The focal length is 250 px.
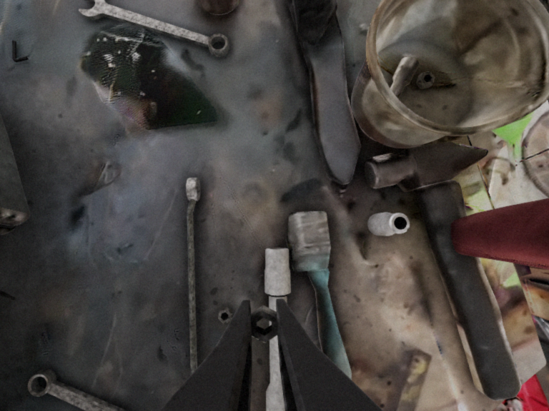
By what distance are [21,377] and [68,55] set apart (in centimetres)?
30.1

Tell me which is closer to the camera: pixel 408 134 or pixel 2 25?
pixel 408 134

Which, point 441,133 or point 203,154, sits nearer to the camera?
point 441,133

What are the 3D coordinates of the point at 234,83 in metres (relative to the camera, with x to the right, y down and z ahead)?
(-0.041, -0.121, 0.245)

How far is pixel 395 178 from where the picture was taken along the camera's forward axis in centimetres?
22.2

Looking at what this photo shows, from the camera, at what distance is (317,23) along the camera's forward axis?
22.0 centimetres

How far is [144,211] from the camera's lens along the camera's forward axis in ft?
0.74

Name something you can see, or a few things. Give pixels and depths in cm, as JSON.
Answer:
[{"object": "silver socket extension", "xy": [280, 264], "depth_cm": 20.8}, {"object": "long thin spanner", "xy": [193, 193], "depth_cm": 21.0}, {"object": "silver wrench", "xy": [128, 17], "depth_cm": 23.6}, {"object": "teal handled paint brush", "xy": [299, 239], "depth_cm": 22.1}, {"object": "dark grey bar", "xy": [488, 351], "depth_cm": 21.7}]

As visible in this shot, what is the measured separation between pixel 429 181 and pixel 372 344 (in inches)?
6.08

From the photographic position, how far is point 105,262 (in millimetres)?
217

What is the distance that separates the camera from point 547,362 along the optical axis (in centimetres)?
75.9

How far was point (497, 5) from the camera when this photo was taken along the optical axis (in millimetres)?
173

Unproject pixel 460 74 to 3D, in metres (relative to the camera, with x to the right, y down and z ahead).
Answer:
(0.149, -0.106, 0.209)

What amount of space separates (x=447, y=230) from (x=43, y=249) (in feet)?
1.19

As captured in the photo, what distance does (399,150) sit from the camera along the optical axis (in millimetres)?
250

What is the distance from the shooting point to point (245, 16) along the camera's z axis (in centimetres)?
25.3

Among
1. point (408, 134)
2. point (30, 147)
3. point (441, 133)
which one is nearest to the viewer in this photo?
point (441, 133)

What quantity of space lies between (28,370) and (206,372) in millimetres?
267
